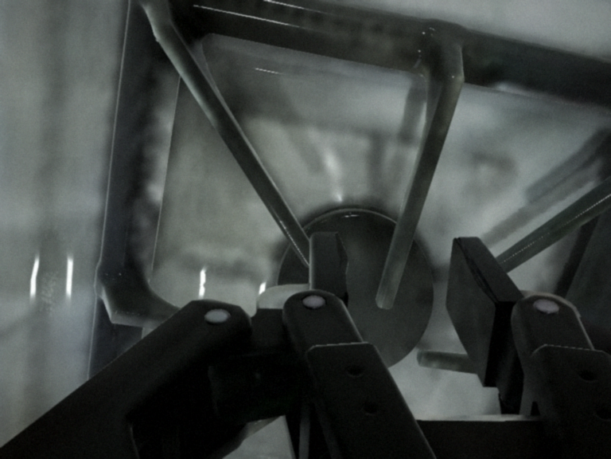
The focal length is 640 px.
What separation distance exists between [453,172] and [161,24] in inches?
5.57

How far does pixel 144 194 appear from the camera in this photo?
0.259m

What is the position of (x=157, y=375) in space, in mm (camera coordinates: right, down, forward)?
(-23, 23, 99)

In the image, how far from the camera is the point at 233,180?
0.281m

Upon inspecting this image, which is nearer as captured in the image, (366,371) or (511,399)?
(366,371)

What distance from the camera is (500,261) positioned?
0.254 meters

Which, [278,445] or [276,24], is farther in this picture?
[278,445]

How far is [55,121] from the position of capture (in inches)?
9.82

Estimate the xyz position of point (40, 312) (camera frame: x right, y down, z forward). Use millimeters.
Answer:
(-116, 36, 281)

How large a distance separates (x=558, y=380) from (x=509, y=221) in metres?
0.212

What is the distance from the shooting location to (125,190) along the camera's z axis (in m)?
0.256

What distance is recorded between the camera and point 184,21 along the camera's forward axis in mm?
230

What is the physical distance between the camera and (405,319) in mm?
295

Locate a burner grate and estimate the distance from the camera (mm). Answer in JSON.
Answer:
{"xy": [134, 302], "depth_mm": 259}

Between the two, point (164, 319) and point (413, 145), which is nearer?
point (164, 319)

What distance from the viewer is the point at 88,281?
28.0 centimetres

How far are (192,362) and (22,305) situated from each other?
0.202 m

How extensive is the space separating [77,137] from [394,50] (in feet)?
0.421
